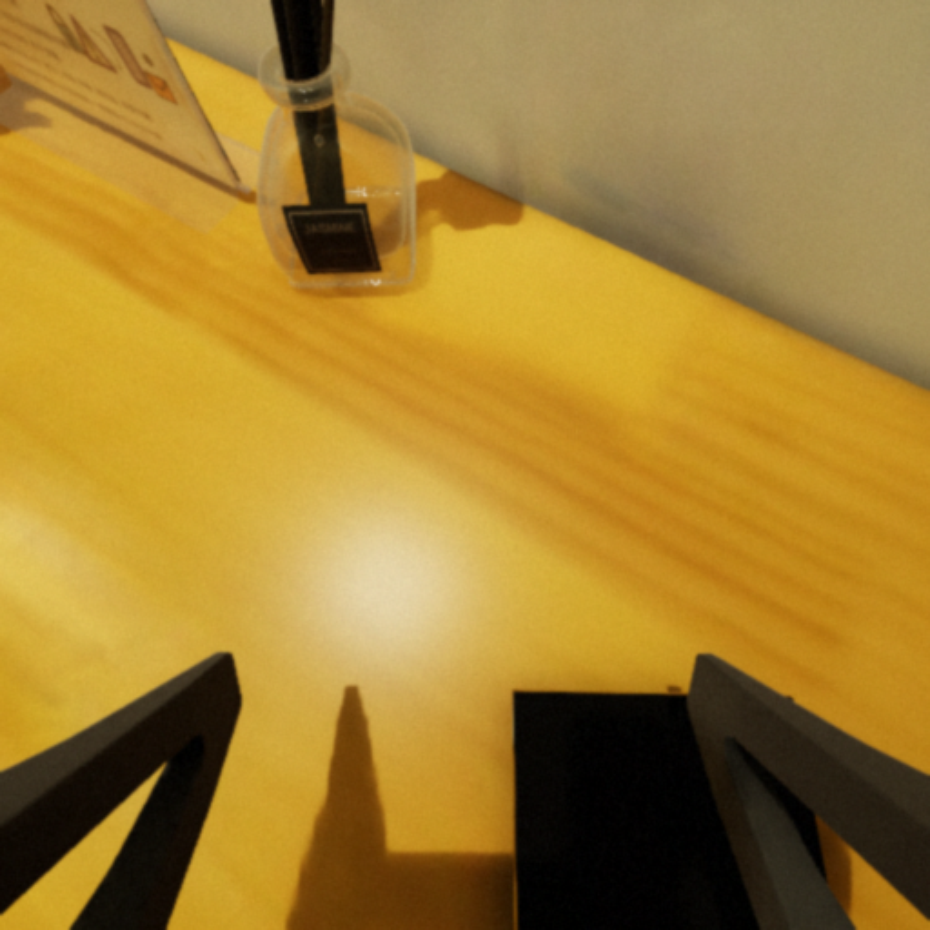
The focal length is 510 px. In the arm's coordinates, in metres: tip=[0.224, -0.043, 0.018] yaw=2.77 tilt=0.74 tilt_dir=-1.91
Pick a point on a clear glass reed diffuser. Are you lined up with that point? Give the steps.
Clear glass reed diffuser: at (336, 193)
Spot straight below the gripper: (469, 669)
Error right in the image ≈ -0.044 m
Error up in the image ≈ 0.148 m
Image right, in the arm's axes = (cos(yaw), sin(yaw)) = (cos(2.77), sin(2.77)) = (-0.932, 0.363)
Image up, in the arm's axes = (-sin(yaw), cos(yaw)) = (-0.363, -0.932)
Move = error right × image right + error up × image up = -0.044 × (-0.932, 0.363) + 0.148 × (-0.363, -0.932) = (-0.013, -0.154) m
Target = tip + move = (0.224, -0.043) + (-0.013, -0.154) = (0.211, -0.197) m
Distance to move = √((-0.013)² + (-0.154)²) = 0.155 m
Lined up (within 0.02 m)? 0.155 ≥ 0.02, so no
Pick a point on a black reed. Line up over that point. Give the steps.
Black reed: at (280, 24)
Spot straight below the gripper: (469, 669)
Error right in the image ≈ -0.053 m
Error up in the image ≈ 0.175 m
Image right, in the arm's axes = (cos(yaw), sin(yaw)) = (cos(2.77), sin(2.77)) = (-0.932, 0.363)
Image up, in the arm's axes = (-sin(yaw), cos(yaw)) = (-0.363, -0.932)
Move = error right × image right + error up × image up = -0.053 × (-0.932, 0.363) + 0.175 × (-0.363, -0.932) = (-0.014, -0.182) m
Target = tip + move = (0.224, -0.043) + (-0.014, -0.182) = (0.210, -0.225) m
Distance to move = √((-0.014)² + (-0.182)²) = 0.183 m
Lined up to begin with (within 0.02 m)? 0.183 ≥ 0.02, so no
